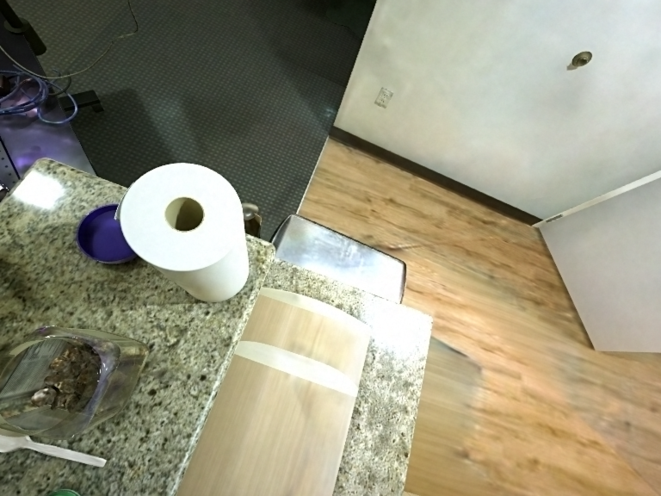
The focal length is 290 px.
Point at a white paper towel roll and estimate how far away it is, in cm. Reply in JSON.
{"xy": [194, 203], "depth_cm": 35.2}
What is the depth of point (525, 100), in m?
1.353
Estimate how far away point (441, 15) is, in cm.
115.9
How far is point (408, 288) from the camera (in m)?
1.751
